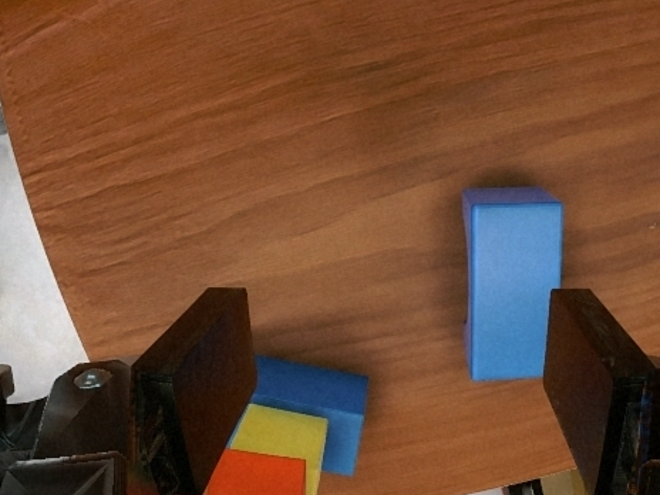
**Question:** Which sits further from the lens, the spot at column 150, row 450 or the blue arch near column 518, row 325? Answer in a sentence.
**Answer:** As for the blue arch near column 518, row 325 and the spot at column 150, row 450, the farther away is the blue arch near column 518, row 325.

**Question:** Which sits further from the lens, the spot at column 561, row 224 or the spot at column 582, row 381? Answer in a sentence.
**Answer:** As for the spot at column 582, row 381 and the spot at column 561, row 224, the farther away is the spot at column 561, row 224.

**Question:** How far is the spot at column 582, row 381 to the spot at column 150, row 450? Answer in a sentence.
**Answer:** The 3D distance between the spot at column 582, row 381 and the spot at column 150, row 450 comes to 2.4 inches.

**Question:** What is the distance between the camera and the spot at column 340, row 390? Answer in a sentence.
**Answer:** The distance from the camera to the spot at column 340, row 390 is 7.9 inches.

**Question:** How far does the spot at column 232, row 198 lie from the point of view of this shot? Answer in a sentence.
**Answer:** Along the camera's viewing axis, the spot at column 232, row 198 is 8.0 inches out.

**Question:** distance from camera to the spot at column 344, row 103? Answer in a sentence.
**Answer:** Along the camera's viewing axis, the spot at column 344, row 103 is 7.4 inches out.

